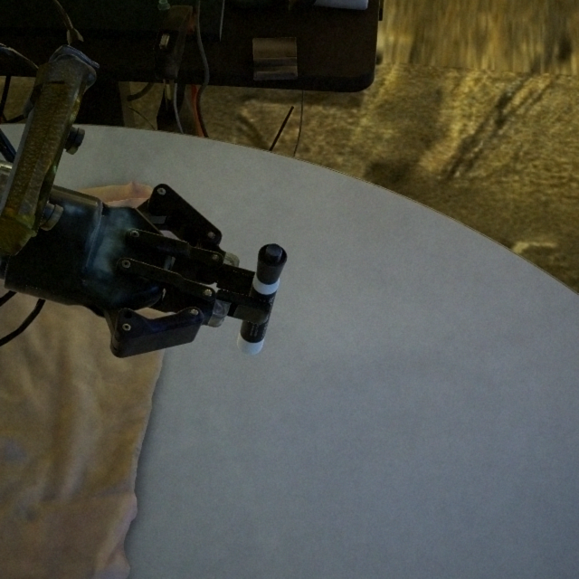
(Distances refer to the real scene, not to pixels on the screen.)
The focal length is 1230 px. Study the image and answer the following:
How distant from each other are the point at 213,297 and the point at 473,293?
32.3 centimetres

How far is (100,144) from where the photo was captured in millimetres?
1195

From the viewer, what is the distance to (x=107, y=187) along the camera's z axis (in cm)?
114.0

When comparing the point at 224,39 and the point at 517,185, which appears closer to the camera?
the point at 224,39

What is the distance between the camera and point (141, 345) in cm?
79.9

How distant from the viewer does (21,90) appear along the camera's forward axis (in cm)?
235.7

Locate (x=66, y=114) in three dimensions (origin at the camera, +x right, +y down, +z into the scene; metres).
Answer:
(-0.137, -0.107, 0.756)

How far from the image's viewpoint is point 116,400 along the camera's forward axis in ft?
3.245

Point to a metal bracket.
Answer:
(270, 67)

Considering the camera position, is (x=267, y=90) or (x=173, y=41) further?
(x=267, y=90)

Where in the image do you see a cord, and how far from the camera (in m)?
[197, 4], 1.236 m

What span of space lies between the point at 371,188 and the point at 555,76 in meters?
1.323

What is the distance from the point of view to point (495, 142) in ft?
7.354

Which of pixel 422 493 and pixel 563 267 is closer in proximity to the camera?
pixel 422 493

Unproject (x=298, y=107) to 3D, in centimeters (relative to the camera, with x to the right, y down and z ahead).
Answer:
(1.6, -34.1, 231.3)

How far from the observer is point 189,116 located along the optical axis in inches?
50.47

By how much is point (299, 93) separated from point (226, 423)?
1442 millimetres

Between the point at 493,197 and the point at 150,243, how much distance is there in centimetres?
140.8

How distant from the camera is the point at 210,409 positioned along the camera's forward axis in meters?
0.988
